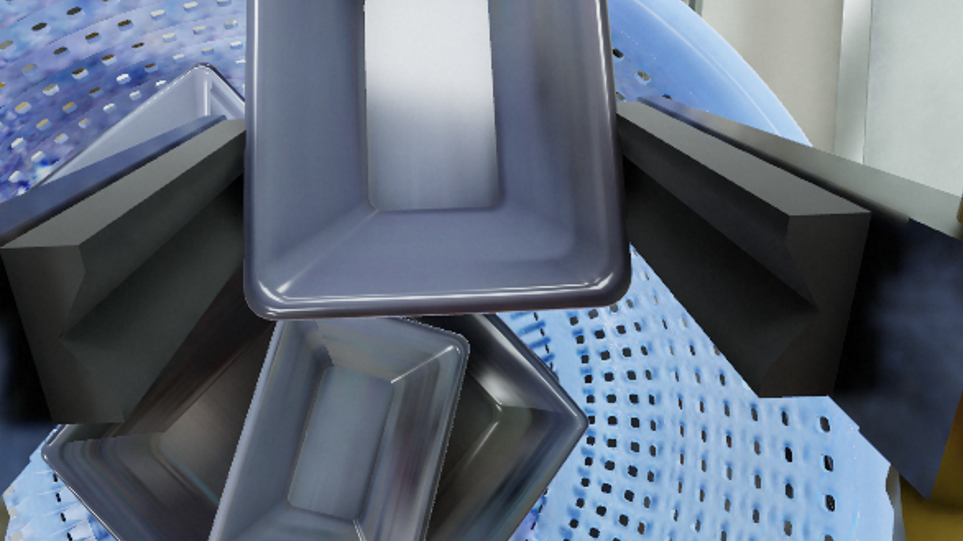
Input: Looking at the image, how far left or right of the fingertips is the small grey rectangular dish located at (303, 505) in cm? Number only. Positive means right.
Output: -4.5
Input: How much reach is still needed along the approach axis to get level with the small grey rectangular dish located at (303, 505) in cm? Number only.
Output: 4.1
